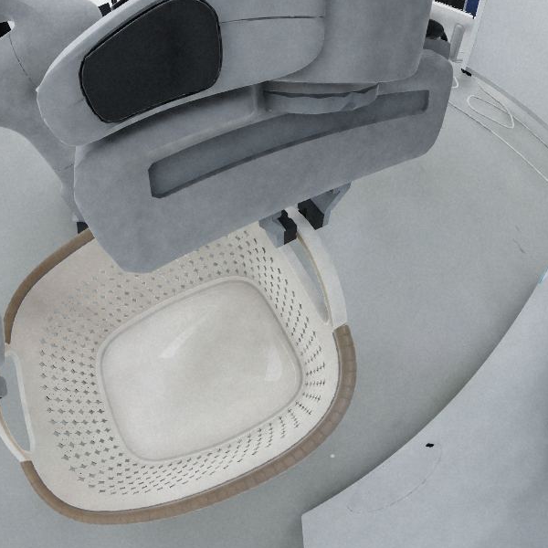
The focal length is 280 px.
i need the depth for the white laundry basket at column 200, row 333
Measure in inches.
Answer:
I'd say 12.3 in.
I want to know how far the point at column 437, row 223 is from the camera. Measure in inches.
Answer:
I'd say 17.5 in.
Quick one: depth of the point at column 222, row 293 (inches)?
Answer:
It's 13.3 in away.
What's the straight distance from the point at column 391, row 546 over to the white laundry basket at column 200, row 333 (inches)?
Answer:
About 11.2 in, straight-line.
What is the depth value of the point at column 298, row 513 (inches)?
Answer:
The point at column 298, row 513 sits about 10.1 in away.
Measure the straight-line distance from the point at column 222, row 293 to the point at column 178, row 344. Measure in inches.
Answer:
I get 3.3 in.
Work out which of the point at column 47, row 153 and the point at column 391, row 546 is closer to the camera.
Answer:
The point at column 391, row 546, it seems.
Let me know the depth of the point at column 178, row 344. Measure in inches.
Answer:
I'd estimate 12.1 in.
